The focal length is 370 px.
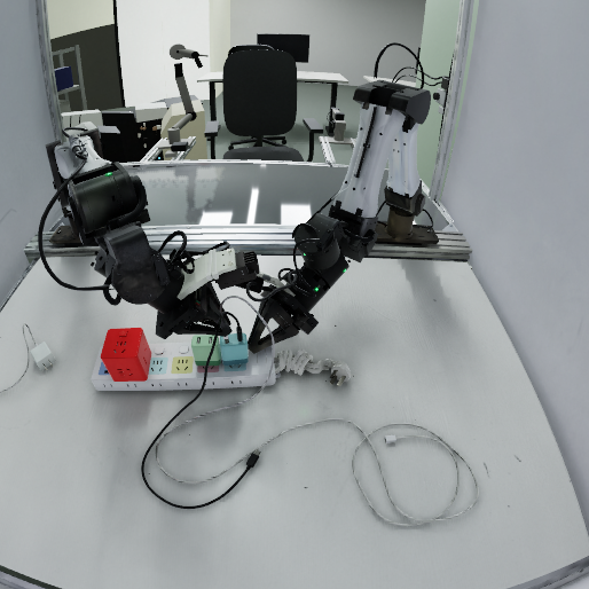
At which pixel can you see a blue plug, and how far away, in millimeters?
(237, 355), 539 millimeters

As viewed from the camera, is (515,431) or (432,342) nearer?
(515,431)

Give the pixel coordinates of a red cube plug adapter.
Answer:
[126,364]

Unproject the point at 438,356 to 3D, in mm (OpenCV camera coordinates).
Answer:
(256, 111, 613)

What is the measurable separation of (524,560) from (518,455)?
0.561 feet

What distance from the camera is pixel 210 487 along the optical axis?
16.88 inches

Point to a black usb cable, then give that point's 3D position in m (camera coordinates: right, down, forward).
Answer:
(254,456), at (-0.054, 0.219, 0.461)

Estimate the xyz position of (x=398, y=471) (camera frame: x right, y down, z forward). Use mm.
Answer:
(143, 245, 453)

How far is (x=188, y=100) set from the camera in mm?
1401

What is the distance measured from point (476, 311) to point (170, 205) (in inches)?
33.65

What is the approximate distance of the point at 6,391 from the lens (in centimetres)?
50.1

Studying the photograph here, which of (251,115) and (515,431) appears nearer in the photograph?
(515,431)

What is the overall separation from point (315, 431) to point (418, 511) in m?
0.187

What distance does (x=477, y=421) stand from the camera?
0.511 m

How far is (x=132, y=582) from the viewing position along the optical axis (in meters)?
0.316

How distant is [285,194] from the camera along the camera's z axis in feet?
3.520

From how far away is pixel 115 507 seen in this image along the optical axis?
39.0 cm

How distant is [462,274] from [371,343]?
33.6cm

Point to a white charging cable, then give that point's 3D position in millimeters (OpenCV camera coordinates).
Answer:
[391,439], at (138, 207, 484)

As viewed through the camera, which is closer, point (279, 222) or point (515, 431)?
point (515, 431)

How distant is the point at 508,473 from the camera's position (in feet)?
1.433
